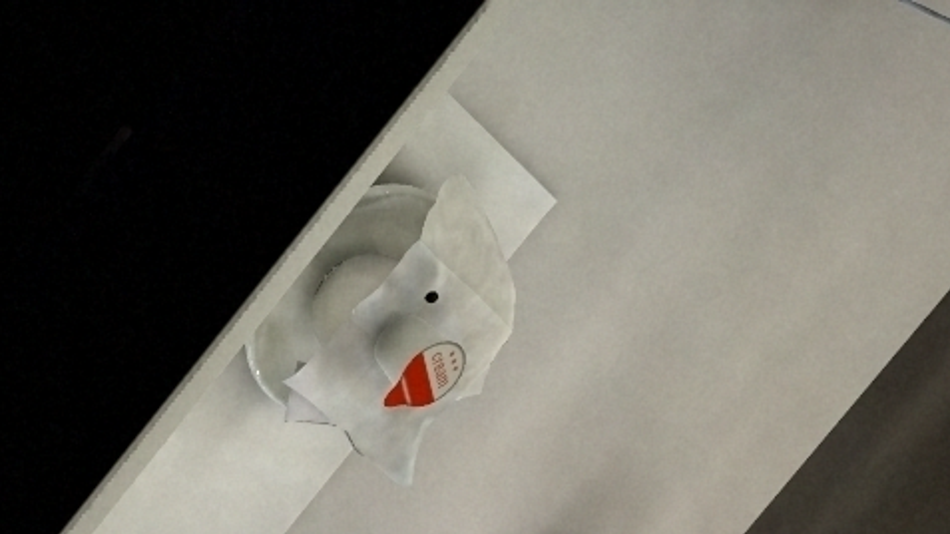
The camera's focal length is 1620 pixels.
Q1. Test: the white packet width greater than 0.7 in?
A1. yes

